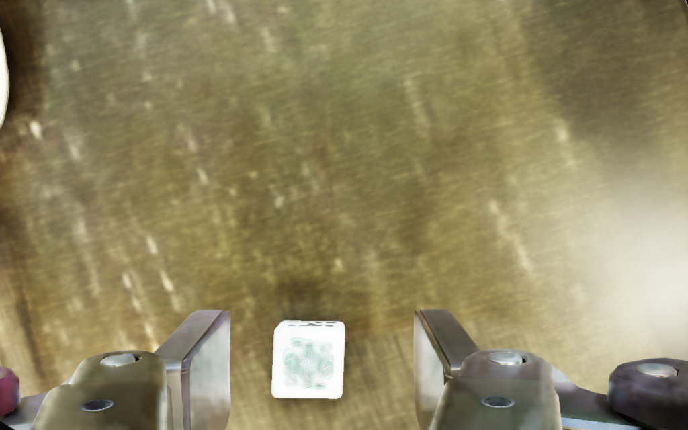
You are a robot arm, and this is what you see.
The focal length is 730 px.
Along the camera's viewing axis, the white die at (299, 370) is 0.16 m out.
